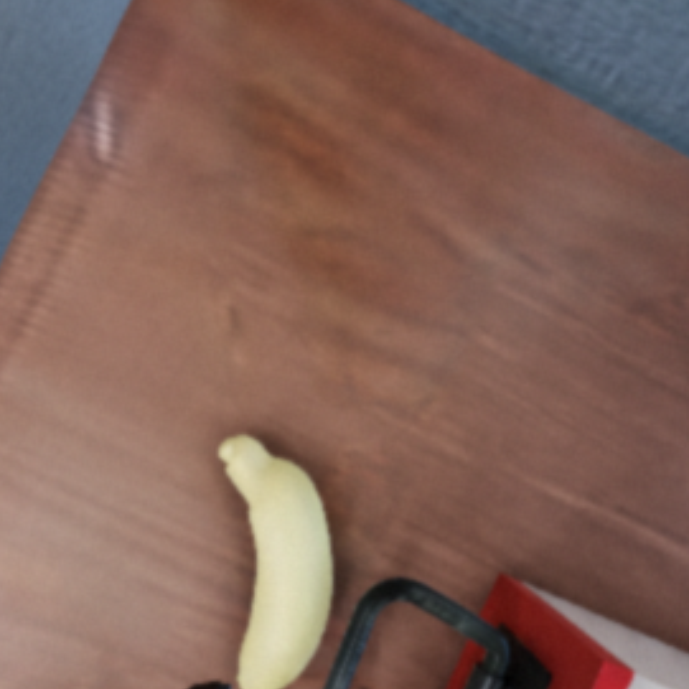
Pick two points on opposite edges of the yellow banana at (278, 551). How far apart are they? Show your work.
True size ≈ 8.4 cm
Edge pixels: (270, 455), (290, 680)
Size in the image = sqrt((290 - 270)^2 + (680 - 455)^2) = 226 px
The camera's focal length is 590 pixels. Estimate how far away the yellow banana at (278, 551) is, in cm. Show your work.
Distance from the camera = focal length * true size / size in the image = 590 * 8.4 / 226 = 21.9 cm
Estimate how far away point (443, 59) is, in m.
0.243
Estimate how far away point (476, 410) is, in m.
0.248
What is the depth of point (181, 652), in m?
0.239
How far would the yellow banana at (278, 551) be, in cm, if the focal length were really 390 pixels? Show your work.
Distance from the camera = focal length * true size / size in the image = 390 * 8.4 / 226 = 14.5 cm
